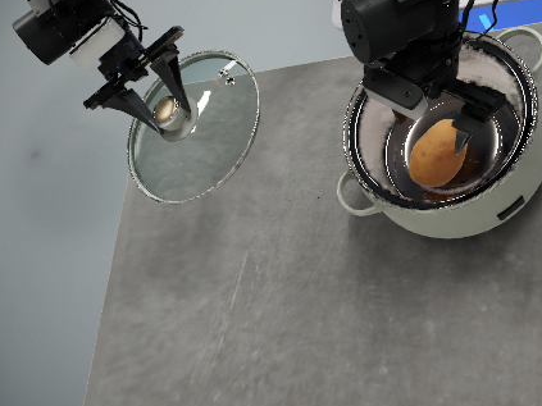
(1) Is it the surface at (378, 18) or the surface at (310, 246) that's closer to the camera?
Solution: The surface at (378, 18).
(2) Can you tell how far the clear glass lid located at (217, 132) is from the camera?
Solution: 76.2cm.
(3) Does the surface at (250, 277) lie farther from the camera than the surface at (404, 223)?
Solution: Yes.
(4) Along the viewing direction, how far away is the surface at (329, 379)?
Solution: 78.4cm.
(5) Estimate how far from the lens the surface at (165, 387) is.
Solution: 92.4cm.
(6) distance camera the surface at (285, 124)
Solution: 96.3cm.
